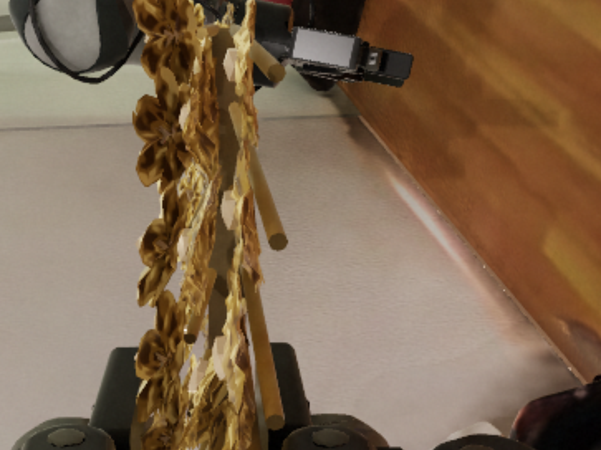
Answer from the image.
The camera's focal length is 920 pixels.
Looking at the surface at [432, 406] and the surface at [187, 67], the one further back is the surface at [432, 406].
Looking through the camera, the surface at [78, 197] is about one hundred fifty centimetres away.
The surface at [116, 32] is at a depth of seventy-one centimetres.
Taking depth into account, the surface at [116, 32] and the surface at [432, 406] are seventy-five centimetres apart.
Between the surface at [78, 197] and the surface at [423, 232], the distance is fifty-nine centimetres.
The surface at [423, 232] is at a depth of one hundred sixty-one centimetres.
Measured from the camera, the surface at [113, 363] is fifteen centimetres away.
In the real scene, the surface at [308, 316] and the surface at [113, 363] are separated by one hundred twenty-two centimetres, point to point.
